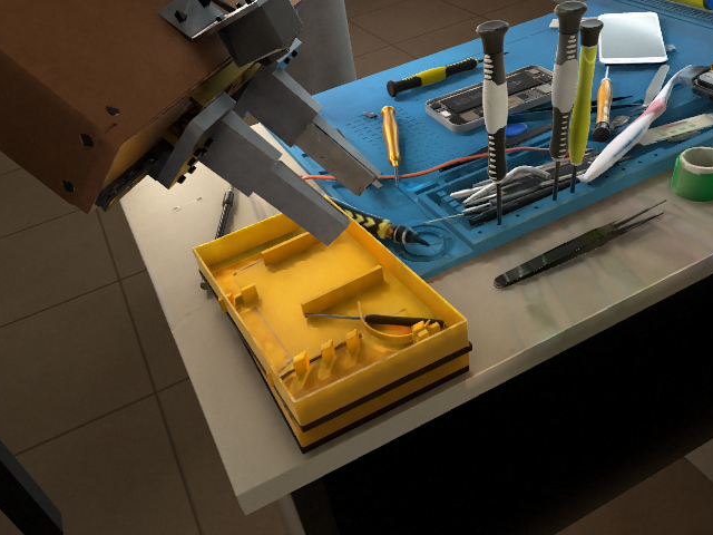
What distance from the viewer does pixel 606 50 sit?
607mm

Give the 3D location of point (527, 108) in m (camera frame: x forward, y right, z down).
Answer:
(0.552, 0.149, -0.138)

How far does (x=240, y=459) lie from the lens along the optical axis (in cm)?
32.0

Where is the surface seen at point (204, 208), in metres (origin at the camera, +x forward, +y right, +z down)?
(0.505, -0.122, -0.047)

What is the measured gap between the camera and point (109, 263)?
1.757m

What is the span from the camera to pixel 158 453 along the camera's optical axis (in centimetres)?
124.5

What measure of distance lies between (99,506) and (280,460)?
1.022 m

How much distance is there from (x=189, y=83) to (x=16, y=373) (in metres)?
1.472

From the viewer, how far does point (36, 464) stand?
1262mm

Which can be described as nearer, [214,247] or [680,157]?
[214,247]

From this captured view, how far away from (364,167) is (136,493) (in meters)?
1.090

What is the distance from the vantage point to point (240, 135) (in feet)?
0.818

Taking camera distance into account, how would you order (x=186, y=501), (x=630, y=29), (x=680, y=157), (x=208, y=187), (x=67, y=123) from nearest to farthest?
(x=67, y=123), (x=680, y=157), (x=208, y=187), (x=630, y=29), (x=186, y=501)

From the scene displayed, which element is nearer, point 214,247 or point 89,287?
point 214,247

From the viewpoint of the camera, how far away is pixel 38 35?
206 millimetres

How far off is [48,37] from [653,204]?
14.99 inches

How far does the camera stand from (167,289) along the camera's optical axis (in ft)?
1.419
